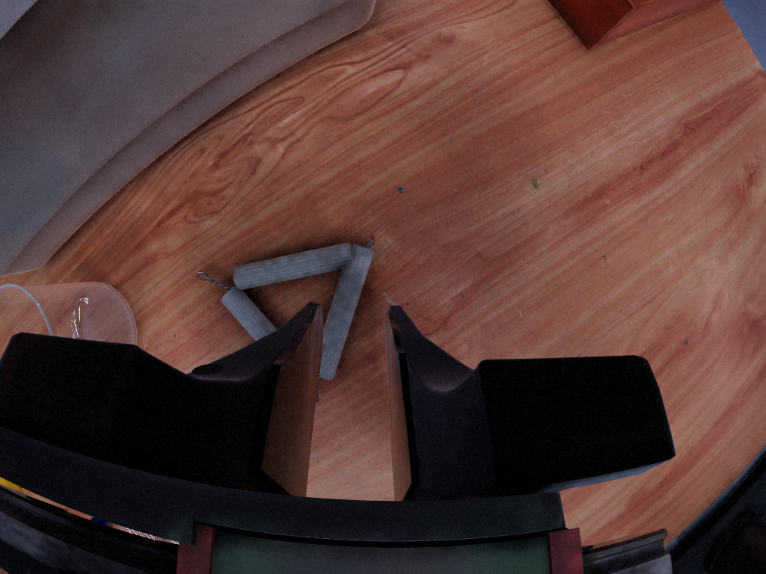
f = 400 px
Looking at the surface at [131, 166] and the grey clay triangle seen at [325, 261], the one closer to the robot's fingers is the grey clay triangle seen at [325, 261].
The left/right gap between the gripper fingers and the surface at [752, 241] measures 26.4 cm to the right.
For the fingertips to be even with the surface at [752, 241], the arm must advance 5.5 cm.
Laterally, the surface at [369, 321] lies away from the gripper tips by 0.4 cm to the right.
